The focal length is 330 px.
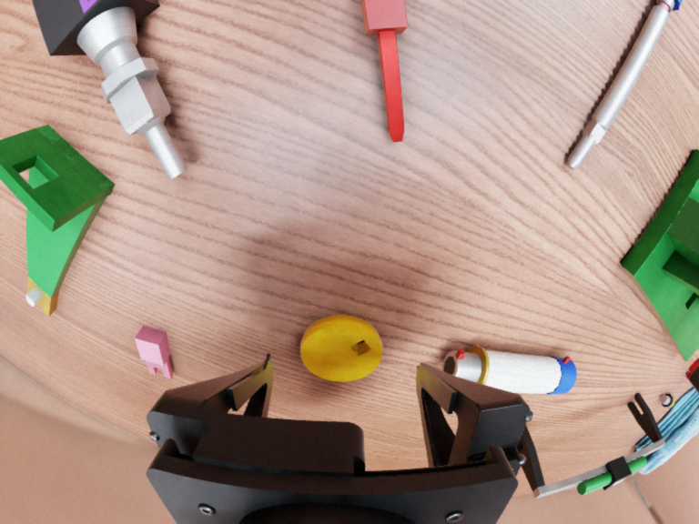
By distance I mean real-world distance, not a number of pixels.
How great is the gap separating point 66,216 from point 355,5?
164 millimetres

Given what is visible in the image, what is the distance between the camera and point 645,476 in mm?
507

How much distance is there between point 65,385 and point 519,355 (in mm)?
448

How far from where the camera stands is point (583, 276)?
0.597 feet

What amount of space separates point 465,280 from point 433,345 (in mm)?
52

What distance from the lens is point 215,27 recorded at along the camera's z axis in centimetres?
11.2

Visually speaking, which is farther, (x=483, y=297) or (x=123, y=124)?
(x=483, y=297)

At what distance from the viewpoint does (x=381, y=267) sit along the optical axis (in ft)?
0.578

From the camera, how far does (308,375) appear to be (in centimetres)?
22.0

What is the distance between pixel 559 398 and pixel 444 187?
0.255m

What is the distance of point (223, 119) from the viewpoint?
0.443ft

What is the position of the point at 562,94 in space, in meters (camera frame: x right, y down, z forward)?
(0.109, -0.086, 0.127)

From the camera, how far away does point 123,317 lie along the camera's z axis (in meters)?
0.195

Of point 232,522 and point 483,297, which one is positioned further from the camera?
point 483,297

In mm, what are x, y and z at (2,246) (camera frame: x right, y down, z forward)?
(-297, -13, 163)

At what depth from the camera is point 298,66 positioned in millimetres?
125

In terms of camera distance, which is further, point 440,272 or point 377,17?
point 440,272
